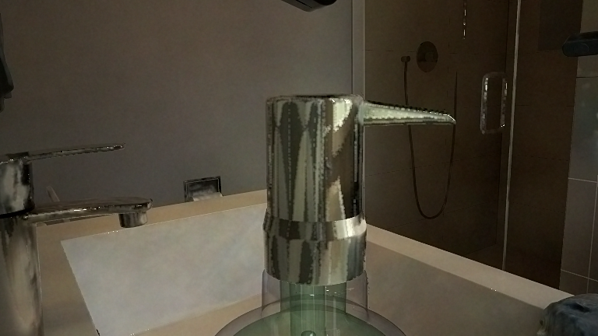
the surface at (131, 144)–the surface at (2, 19) distance: 1.7 feet
the surface at (253, 37) z distance from camera: 5.8 feet
estimated 3D distance, the surface at (133, 119) to the surface at (82, 330): 4.2 feet
depth of the surface at (133, 119): 5.1 feet
nearer of the surface at (131, 144) and the surface at (279, 24): the surface at (131, 144)
the surface at (582, 201) camera depth: 4.2 feet
